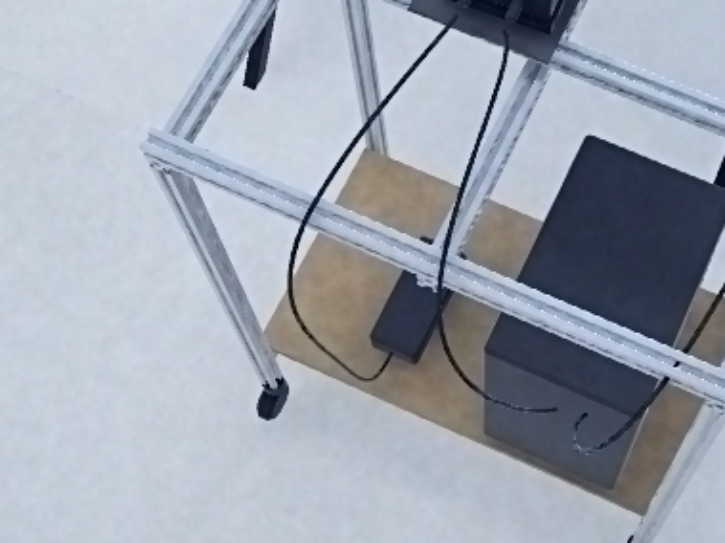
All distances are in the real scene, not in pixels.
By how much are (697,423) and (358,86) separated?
64.1 cm

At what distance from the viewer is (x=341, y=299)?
5.281ft

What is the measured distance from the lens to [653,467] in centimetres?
150.5

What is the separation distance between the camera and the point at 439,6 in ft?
3.65

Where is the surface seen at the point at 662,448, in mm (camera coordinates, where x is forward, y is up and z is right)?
(1512, -198, 335)

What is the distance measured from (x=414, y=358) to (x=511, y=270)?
0.538 feet

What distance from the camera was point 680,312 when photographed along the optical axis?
1.25 metres

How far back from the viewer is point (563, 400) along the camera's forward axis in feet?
4.19

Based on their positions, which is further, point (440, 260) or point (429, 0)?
point (429, 0)

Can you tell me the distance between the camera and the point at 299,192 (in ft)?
3.50

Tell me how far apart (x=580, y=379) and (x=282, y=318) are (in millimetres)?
471

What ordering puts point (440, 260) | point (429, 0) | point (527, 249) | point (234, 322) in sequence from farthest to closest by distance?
point (527, 249) > point (234, 322) > point (429, 0) > point (440, 260)

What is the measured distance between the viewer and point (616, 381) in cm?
123.5

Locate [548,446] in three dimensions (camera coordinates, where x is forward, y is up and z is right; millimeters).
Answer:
(1449, -186, 197)

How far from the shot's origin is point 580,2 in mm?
1133

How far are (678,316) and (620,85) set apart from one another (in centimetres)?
27.1

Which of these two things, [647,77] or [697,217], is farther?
[697,217]

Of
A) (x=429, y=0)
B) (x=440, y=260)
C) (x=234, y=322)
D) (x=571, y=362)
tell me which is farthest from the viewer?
(x=234, y=322)

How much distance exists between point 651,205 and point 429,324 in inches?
13.67

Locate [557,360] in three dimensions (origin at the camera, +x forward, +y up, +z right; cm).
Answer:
(124.7, -8.2, 17.8)

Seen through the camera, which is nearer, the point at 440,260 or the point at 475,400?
the point at 440,260

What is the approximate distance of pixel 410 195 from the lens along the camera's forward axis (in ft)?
5.42

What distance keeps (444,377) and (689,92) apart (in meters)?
0.58
